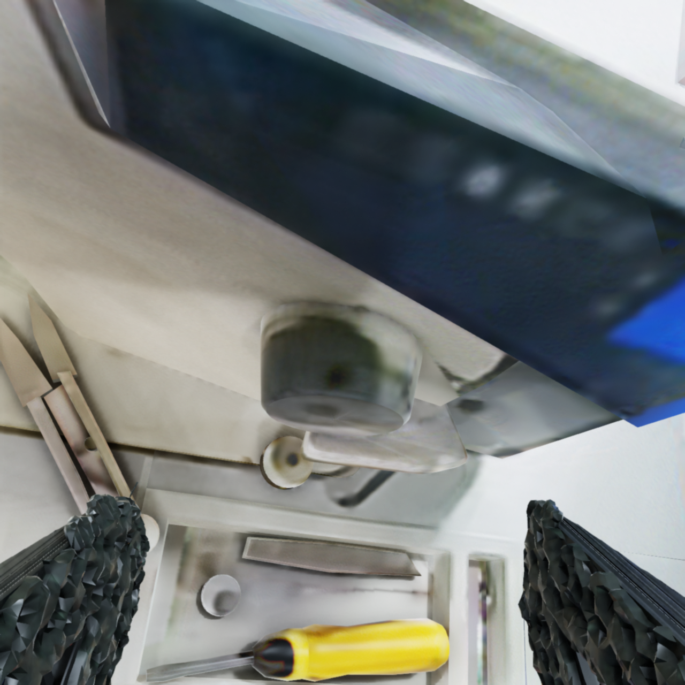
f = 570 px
Work out whether the small round disc at (x=226, y=601) or the dark cylindrical knob at (x=331, y=371) is the more distant one. Use a full sentence. Of the two, the small round disc at (x=226, y=601) and the dark cylindrical knob at (x=331, y=371), the farther is the small round disc.
Work out whether the spot at pixel (x=251, y=295) or the metal thread snips at (x=73, y=404) is the more distant one. Use a full sentence. Of the two, the spot at pixel (x=251, y=295) and the metal thread snips at (x=73, y=404), the farther is the metal thread snips at (x=73, y=404).
Work out whether the metal bobbin at (x=283, y=474) or the spot at pixel (x=305, y=269) is the more distant one. Use a full sentence. Of the two, the metal bobbin at (x=283, y=474) and the spot at pixel (x=305, y=269), the farther is the metal bobbin at (x=283, y=474).
Work out whether the spot at pixel (x=232, y=556) or the spot at pixel (x=139, y=84) is the more distant one. Use a full sentence. Of the two, the spot at pixel (x=232, y=556) and the spot at pixel (x=139, y=84), the farther is the spot at pixel (x=232, y=556).
